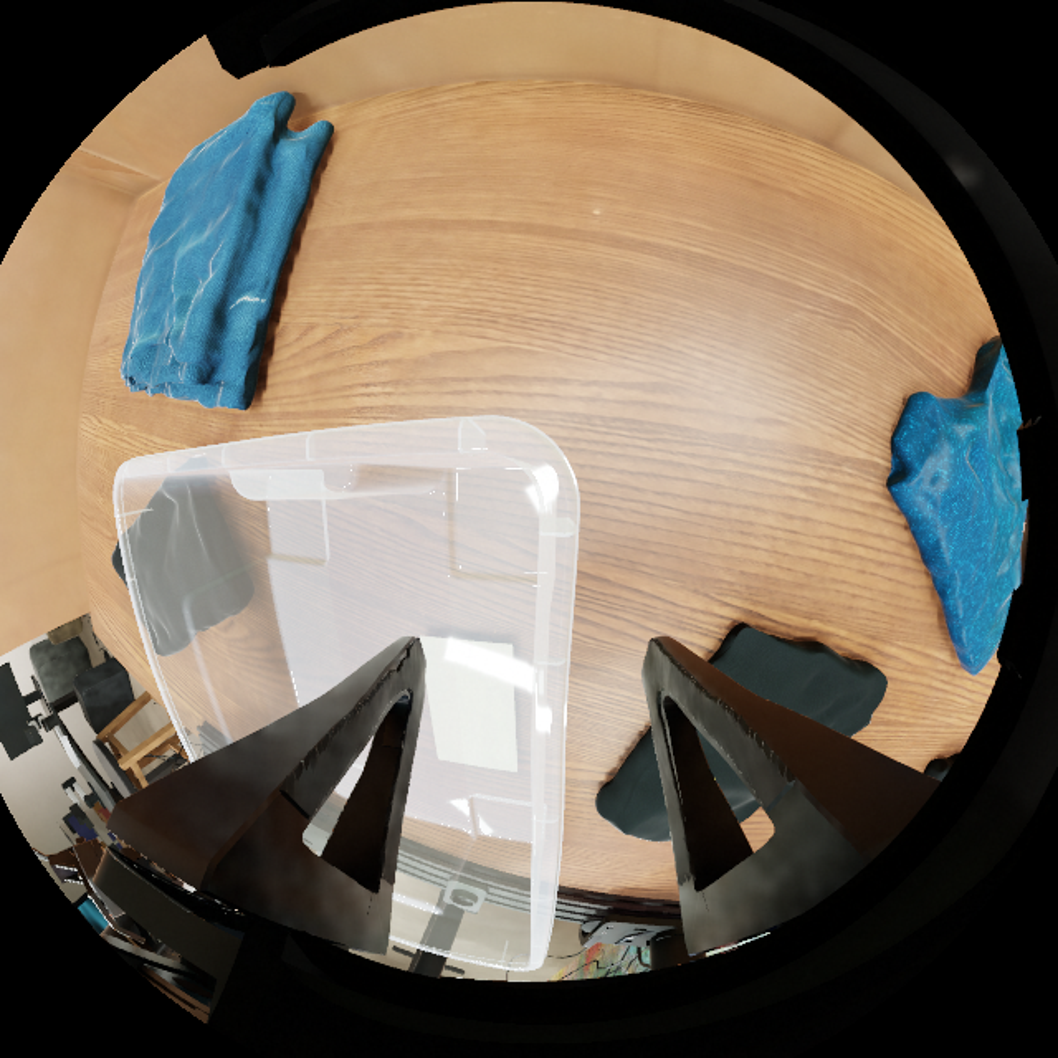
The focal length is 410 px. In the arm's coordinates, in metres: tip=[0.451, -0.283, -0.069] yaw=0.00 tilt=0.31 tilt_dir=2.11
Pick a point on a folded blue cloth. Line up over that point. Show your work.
Folded blue cloth: pixel (266, 182)
Where the gripper would land: (546, 626)
Gap right in the image ≈ -0.246 m
Gap up in the image ≈ 0.302 m
Image right, in the arm's axes = (cos(yaw), sin(yaw)) = (cos(0.00), sin(0.00)) = (1.000, 0.000)
Image up, in the arm's axes = (-sin(yaw), cos(yaw)) = (0.000, 1.000)
Move = gap right × image right + gap up × image up = -0.246 × (1.000, 0.000) + 0.302 × (0.000, 1.000) = (-0.246, 0.302) m
Target = tip + move = (0.451, -0.283) + (-0.246, 0.302) = (0.205, 0.019) m
Length of the move = √((-0.246)² + 0.302²) = 0.390 m
Lined up before moving (within 0.02 m)? 0.390 ≥ 0.02, so no
